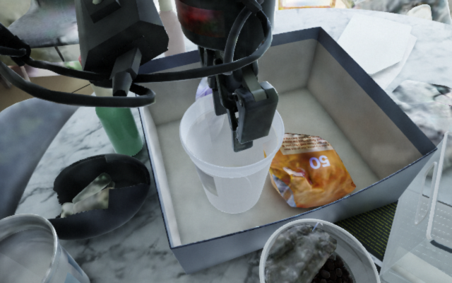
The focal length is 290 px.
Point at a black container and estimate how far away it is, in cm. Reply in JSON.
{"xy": [94, 200], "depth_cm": 37.2}
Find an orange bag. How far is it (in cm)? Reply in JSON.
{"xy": [322, 175], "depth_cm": 37.2}
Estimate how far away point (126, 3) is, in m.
0.14
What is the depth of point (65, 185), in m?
0.42
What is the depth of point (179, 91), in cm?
48.3
